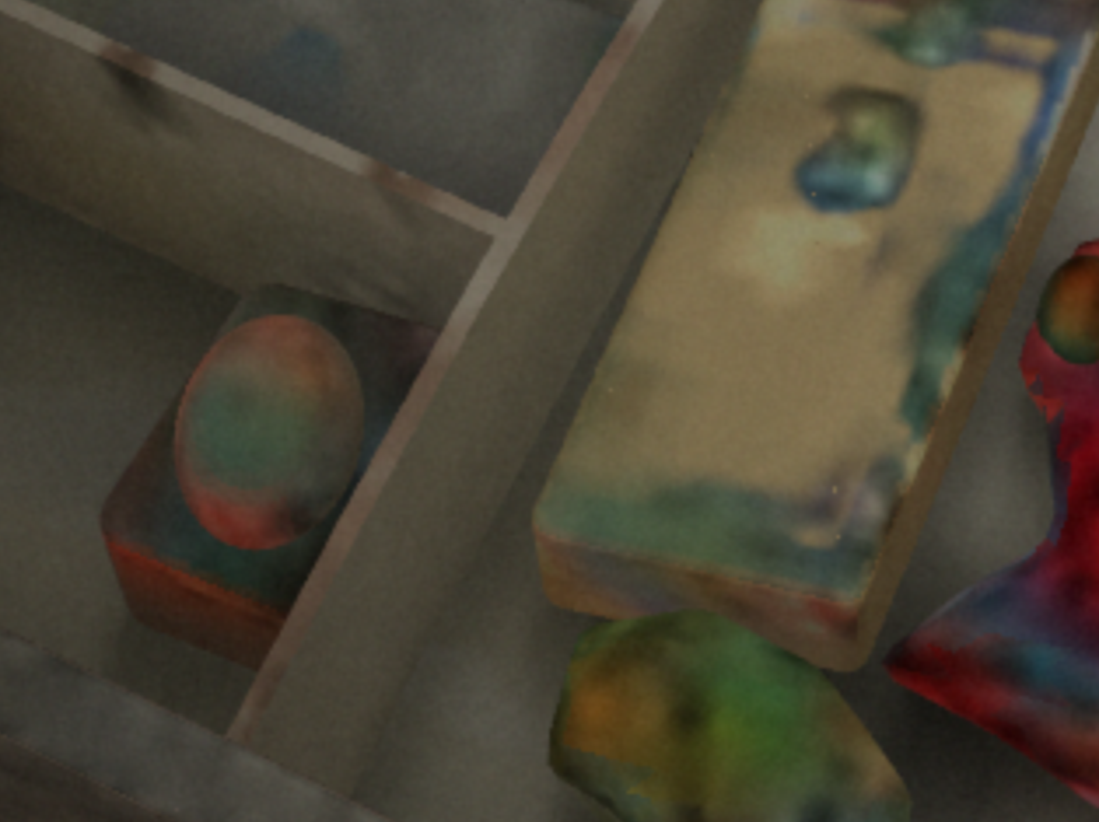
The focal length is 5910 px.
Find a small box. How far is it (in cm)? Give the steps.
Location: (929, 85)
Endpoints: (662, 223), (992, 360)
Size in pixels = sqrt((992 - 662)^2 + (360 - 223)^2) = 357 px
True size: about 2.9 cm
Depth = focal length * true size / size in pixels = 5910 * 2.9 / 357 = 48.0 cm
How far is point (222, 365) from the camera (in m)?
0.46
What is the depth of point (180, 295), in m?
0.49
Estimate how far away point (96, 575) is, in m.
0.48
